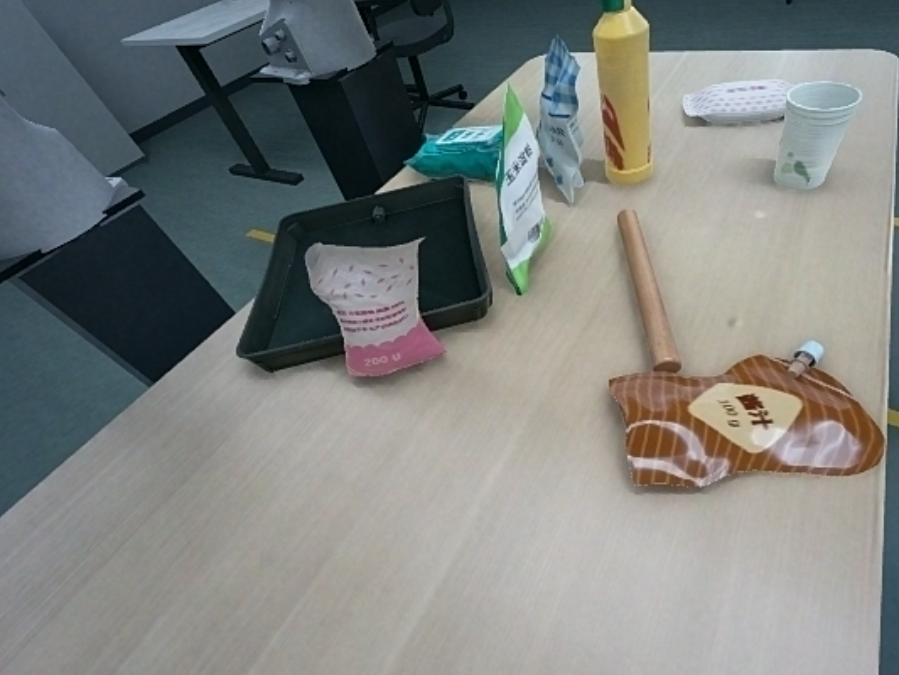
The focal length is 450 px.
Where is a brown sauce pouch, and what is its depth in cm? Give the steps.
Position in the image: (775, 431)
Opposite edges: (626, 426), (866, 411)
Apparent size = sqrt((866 - 626)**2 + (426 - 411)**2) = 240 px
True size ~ 18.9 cm
Distance = focal length * true size / apparent size = 450 * 18.9 / 240 = 35.4 cm
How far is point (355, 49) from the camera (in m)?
0.749
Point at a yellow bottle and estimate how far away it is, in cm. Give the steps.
Position in the image: (631, 43)
Opposite edges: (598, 91), (649, 89)
Apparent size = sqrt((649 - 598)**2 + (91 - 89)**2) = 51 px
True size ~ 6.0 cm
Distance = focal length * true size / apparent size = 450 * 6.0 / 51 = 52.9 cm
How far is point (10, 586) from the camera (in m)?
0.388
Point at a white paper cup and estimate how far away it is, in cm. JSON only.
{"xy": [815, 120], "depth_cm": 49.9}
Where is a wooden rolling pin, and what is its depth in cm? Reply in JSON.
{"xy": [662, 351], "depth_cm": 40.6}
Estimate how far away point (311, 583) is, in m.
0.348
